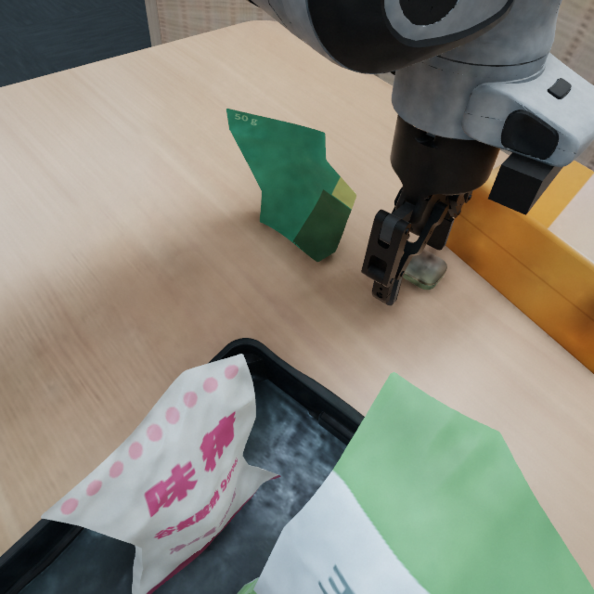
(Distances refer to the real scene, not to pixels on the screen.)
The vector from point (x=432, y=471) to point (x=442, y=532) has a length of 2.2 cm.
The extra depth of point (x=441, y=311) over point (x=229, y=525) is 12.7 cm.
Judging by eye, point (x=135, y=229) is 47.4 cm from the camera.
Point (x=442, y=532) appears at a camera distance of 17.5 cm.
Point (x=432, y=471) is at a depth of 18.6 cm.
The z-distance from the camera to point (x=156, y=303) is 41.9 cm.
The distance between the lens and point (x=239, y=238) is 47.7 cm.
